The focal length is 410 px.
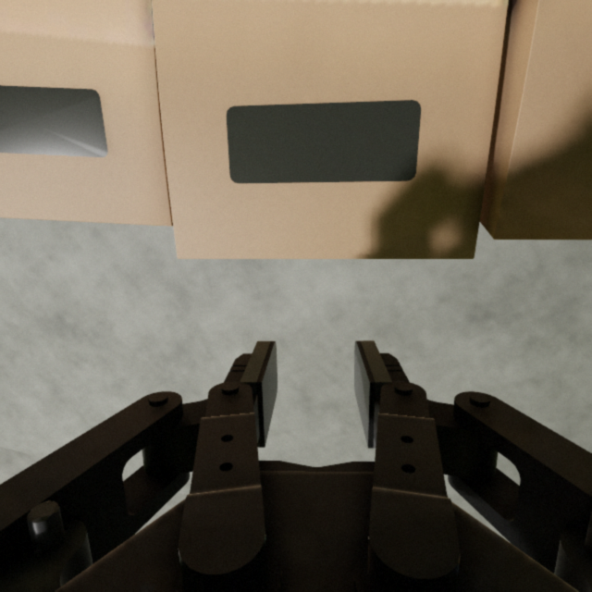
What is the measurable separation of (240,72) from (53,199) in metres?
0.126

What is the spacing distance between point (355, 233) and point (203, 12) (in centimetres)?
10.8

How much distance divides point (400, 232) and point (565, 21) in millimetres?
89

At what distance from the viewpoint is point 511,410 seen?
101 millimetres

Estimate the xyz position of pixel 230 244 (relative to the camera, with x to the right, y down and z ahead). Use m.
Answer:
(-0.031, -0.024, 0.192)

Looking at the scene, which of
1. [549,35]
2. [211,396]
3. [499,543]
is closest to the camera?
[499,543]

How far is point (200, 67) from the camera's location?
0.168 m

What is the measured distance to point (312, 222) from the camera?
0.185 metres

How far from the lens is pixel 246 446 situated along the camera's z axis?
0.267 feet

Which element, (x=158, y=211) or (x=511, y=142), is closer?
(x=511, y=142)

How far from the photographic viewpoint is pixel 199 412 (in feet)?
0.372

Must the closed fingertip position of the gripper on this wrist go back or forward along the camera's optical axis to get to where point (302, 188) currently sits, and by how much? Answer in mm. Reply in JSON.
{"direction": "forward", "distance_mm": 27}

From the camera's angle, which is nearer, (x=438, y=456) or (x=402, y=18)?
(x=438, y=456)

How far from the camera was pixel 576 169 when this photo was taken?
15.4 centimetres

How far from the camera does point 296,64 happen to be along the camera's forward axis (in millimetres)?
164

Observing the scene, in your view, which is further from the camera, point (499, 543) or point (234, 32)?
point (234, 32)

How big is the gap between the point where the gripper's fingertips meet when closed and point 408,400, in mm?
50

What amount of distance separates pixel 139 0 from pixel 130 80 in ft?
0.106

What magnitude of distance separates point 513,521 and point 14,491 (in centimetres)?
10.3

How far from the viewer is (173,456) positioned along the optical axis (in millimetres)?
108

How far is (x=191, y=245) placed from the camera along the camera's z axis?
0.637 feet

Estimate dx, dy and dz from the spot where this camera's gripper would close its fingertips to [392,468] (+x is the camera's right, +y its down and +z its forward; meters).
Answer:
(0.010, 0.003, -0.079)

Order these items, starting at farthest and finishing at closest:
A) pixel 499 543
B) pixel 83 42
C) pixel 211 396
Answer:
pixel 83 42
pixel 211 396
pixel 499 543

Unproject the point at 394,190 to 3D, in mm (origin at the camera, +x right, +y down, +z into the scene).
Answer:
(42, -46, 177)

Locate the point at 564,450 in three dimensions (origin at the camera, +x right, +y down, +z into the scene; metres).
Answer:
(0.056, 0.032, 0.086)

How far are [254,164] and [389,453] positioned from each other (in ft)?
0.449

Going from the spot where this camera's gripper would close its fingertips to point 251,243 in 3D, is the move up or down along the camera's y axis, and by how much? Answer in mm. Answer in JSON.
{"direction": "up", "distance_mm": 52}
